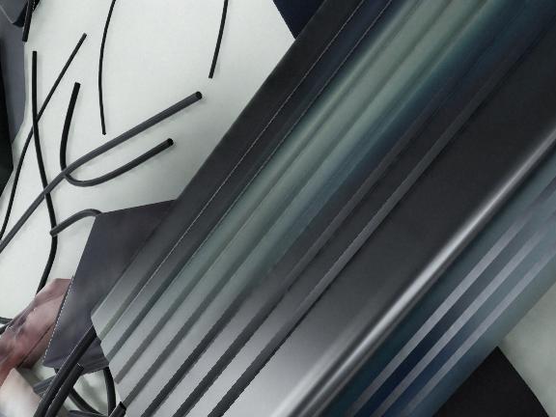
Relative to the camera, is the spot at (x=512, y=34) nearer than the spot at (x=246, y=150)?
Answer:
Yes.
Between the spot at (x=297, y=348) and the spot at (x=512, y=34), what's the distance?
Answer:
10.2 cm.
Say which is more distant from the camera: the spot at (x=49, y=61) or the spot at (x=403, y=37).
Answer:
The spot at (x=49, y=61).
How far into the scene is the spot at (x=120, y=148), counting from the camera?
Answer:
47.1 cm.
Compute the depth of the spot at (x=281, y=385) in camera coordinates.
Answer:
21.5 cm.
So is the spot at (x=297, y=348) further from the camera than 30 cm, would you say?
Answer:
No.
